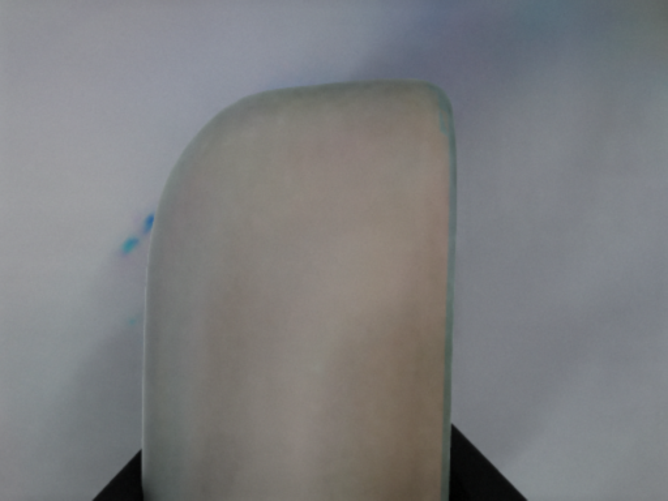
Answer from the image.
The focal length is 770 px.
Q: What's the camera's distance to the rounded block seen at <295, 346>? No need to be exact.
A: Around 8 centimetres
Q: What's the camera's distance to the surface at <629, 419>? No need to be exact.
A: Around 17 centimetres
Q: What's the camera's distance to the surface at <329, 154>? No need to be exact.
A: Around 8 centimetres
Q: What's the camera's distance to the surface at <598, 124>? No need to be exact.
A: Around 16 centimetres
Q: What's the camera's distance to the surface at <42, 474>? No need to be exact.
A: Around 17 centimetres
